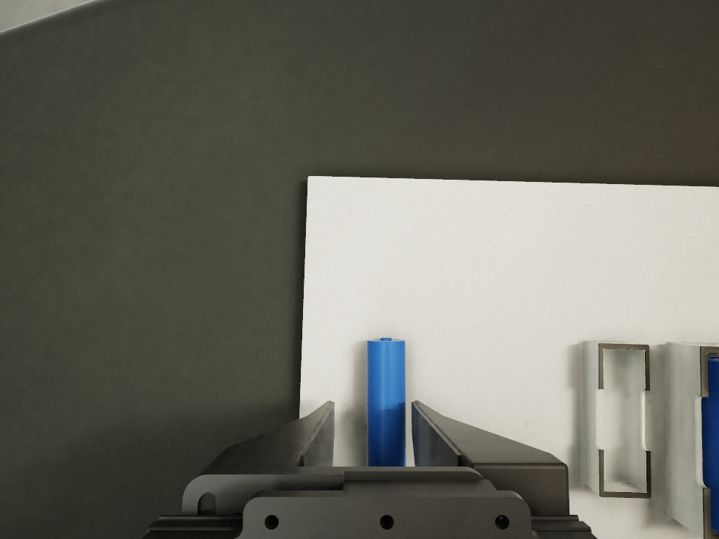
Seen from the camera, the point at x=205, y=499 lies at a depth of 4.0 inches.
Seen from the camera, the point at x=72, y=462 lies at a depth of 7.9 inches.
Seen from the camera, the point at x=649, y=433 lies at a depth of 7.7 inches.
